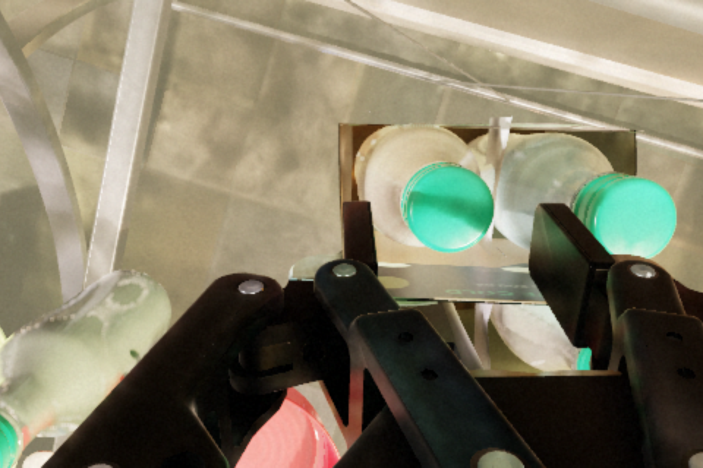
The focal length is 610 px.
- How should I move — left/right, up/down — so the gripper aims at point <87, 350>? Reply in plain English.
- 132 mm to the left and 76 mm down to line up with point <87, 350>.
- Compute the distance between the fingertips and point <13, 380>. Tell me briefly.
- 168 mm in a straight line.
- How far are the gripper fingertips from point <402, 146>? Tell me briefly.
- The gap is 64 mm.
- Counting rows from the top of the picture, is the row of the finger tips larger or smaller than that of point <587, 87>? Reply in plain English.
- The row number is larger for the finger tips.
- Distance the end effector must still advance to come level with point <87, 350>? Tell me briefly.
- Close to 51 mm.
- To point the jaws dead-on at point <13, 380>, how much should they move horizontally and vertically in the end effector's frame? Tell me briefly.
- It's 149 mm to the left and 72 mm down.
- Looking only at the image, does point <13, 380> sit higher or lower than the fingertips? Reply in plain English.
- In the image, point <13, 380> appears lower than the fingertips.
